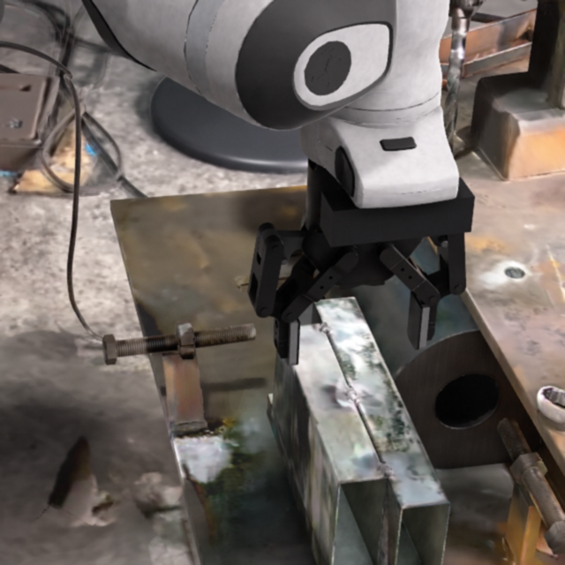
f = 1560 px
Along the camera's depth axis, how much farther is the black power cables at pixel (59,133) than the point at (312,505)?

About 57.0 inches.

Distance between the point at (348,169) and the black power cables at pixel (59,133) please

It comes to 70.8 inches.

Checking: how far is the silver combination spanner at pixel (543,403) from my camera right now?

It's roughly 44.4 inches from the lens.

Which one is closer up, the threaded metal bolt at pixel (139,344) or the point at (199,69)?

The point at (199,69) is in front.

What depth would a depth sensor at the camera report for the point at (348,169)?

Roughly 36.8 inches from the viewpoint.

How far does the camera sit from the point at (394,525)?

44.9 inches.

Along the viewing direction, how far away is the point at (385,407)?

Depth: 47.8 inches.

